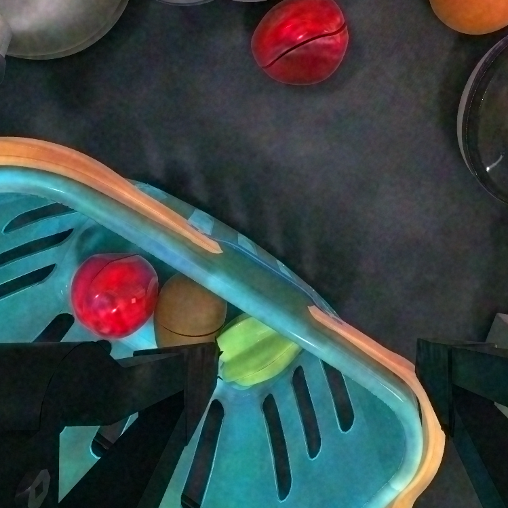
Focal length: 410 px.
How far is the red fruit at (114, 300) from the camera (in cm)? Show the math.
Real span ≈ 5.3 cm
Opposite edges: (114, 253), (114, 338)
Span in the image = 338 - 253 = 85 px
Distance from the camera = focal length × real span / span in the image = 410 × 5.3 / 85 = 25.6 cm
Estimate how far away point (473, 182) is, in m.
0.299
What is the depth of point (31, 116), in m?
0.263
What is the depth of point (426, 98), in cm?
28.0
